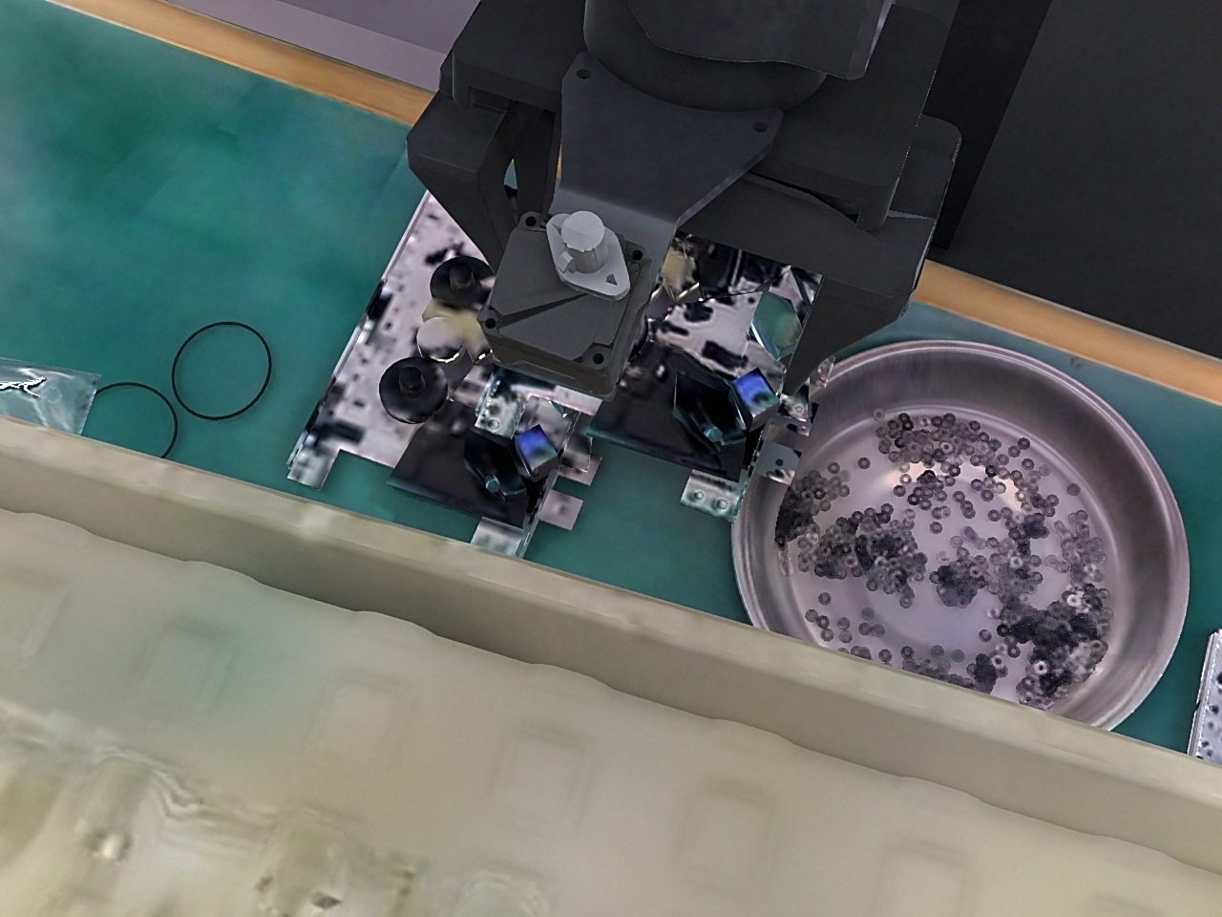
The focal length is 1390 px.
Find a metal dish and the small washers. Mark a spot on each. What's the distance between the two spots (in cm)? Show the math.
Metal dish: at (984, 380), depth ≈ 43.8 cm
Small washers: at (1019, 607), depth ≈ 41.8 cm
Offset in the image plane ≈ 6.9 cm
Depth offset = 43.8 - 41.8 = 2.0 cm
Total distance = √(offset in the image plane² + depth offset²) = √(6.9² + 2.0²) = 7.2 cm
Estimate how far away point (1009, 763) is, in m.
0.217
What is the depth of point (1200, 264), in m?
1.042
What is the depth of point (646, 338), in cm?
40.2
